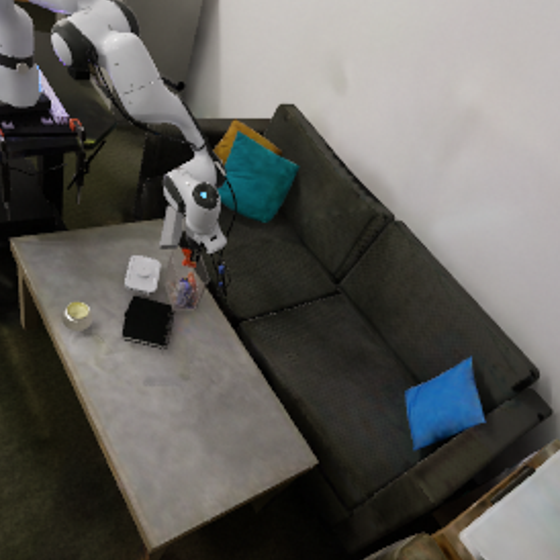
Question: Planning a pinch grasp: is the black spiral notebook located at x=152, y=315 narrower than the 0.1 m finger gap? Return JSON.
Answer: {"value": false}

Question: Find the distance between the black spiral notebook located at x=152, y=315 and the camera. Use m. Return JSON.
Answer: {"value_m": 1.59}

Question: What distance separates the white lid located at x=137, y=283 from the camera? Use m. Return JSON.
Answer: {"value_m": 1.64}

